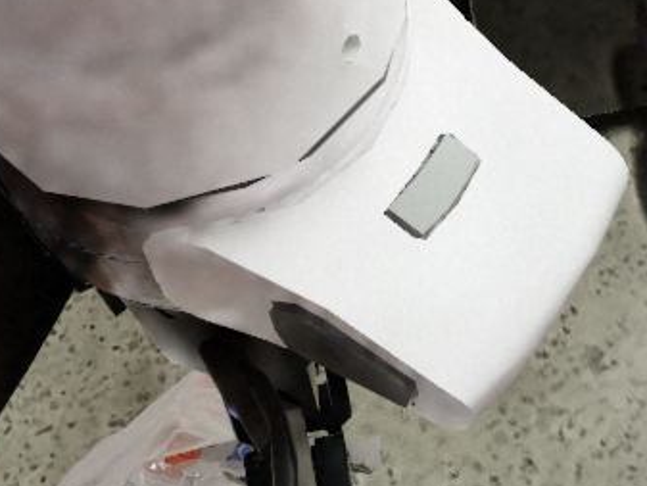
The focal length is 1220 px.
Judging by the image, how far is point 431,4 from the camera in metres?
0.239

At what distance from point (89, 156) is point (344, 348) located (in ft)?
0.193

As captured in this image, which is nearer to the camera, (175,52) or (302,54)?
(175,52)

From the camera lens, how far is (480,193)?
0.747 feet

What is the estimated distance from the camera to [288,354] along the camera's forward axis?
0.979ft

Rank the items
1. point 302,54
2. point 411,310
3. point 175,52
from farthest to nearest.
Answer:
1. point 411,310
2. point 302,54
3. point 175,52

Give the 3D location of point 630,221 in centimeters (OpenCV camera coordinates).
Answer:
(13.7, -1.0, 53.8)

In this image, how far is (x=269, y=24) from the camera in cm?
18.4

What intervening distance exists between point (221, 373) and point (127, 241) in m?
0.059

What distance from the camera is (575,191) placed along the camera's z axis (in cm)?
23.1

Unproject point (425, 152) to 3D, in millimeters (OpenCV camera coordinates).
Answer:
(19, -17, 228)

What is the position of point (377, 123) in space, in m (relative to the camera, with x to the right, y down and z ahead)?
(0.010, -0.022, 0.226)

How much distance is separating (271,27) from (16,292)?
104 mm

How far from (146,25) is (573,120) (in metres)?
0.098

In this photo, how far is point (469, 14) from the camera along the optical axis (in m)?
0.470

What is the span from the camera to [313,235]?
22.1cm

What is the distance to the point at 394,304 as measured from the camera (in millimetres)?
219

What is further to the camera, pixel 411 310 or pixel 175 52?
pixel 411 310

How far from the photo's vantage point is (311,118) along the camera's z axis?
0.684 feet

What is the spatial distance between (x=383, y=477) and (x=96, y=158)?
1.102ft

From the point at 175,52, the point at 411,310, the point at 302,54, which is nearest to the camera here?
the point at 175,52

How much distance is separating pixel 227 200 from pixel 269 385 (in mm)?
63
